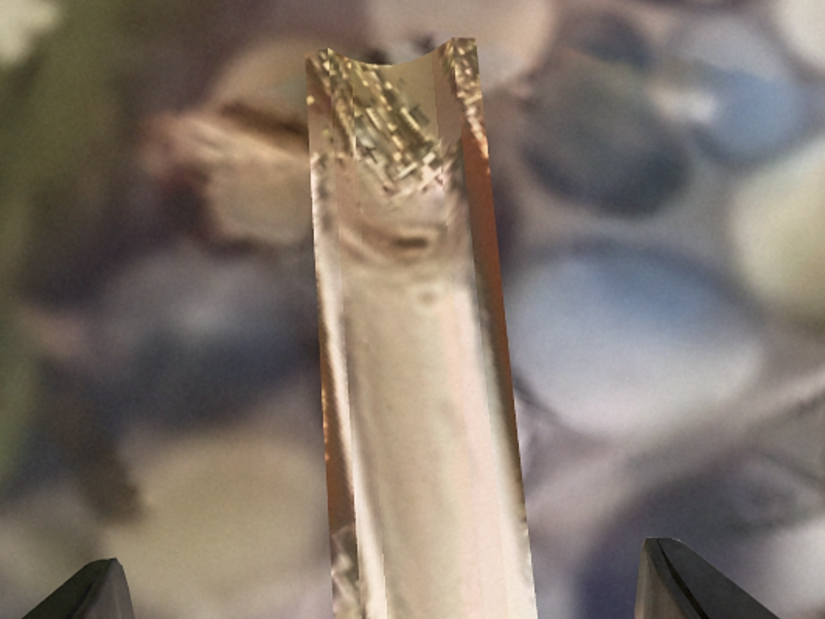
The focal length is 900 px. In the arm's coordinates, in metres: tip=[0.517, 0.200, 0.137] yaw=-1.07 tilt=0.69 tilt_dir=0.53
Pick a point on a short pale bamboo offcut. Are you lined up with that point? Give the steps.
Short pale bamboo offcut: pixel (426, 244)
Where the gripper would land if lowered vertically: (395, 555)
Offset right in the image ~ 0.010 m
Offset up in the image ~ 0.060 m
Image right, in the arm's axes = (cos(yaw), sin(yaw)) = (cos(-1.07), sin(-1.07)) = (0.480, -0.877)
Image up, in the arm's axes = (-sin(yaw), cos(yaw)) = (0.877, 0.480)
Move = offset right * image right + offset up * image up = 0.010 * (0.480, -0.877) + 0.060 * (0.877, 0.480) = (0.057, 0.020) m
New position = tip + move = (0.517, 0.200) + (0.057, 0.020) = (0.574, 0.220) m
Distance to move = sqrt(0.057**2 + 0.020**2) = 0.060 m
Lined up (within 0.02 m)? 0.060 >= 0.02, so no
